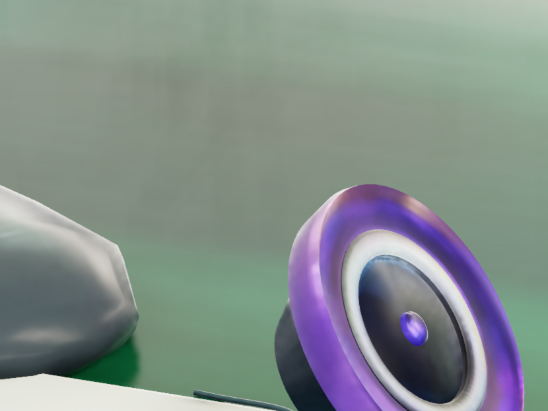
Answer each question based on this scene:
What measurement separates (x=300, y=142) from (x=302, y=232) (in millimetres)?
446

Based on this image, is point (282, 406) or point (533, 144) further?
point (533, 144)

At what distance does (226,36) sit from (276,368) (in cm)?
35.2

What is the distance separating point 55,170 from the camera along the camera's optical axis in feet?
5.35

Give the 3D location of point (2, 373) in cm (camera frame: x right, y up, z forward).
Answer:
(-12.2, -7.5, 143.5)

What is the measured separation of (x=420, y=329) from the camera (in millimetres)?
1224

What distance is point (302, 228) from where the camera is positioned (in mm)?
1217

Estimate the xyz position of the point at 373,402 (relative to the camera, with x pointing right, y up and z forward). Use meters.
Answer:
(0.037, -0.072, 1.174)

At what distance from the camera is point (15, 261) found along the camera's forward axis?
146.6cm

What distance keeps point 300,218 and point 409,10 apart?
9.81 inches

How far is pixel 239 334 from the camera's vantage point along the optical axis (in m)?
1.49

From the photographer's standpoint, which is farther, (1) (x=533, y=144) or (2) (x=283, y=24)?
(2) (x=283, y=24)

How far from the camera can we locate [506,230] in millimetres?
1570

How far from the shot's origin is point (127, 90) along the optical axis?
1.71 m

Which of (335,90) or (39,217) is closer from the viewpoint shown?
(39,217)

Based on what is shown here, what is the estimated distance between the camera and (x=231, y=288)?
4.998ft

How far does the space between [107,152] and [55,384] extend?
0.24 meters
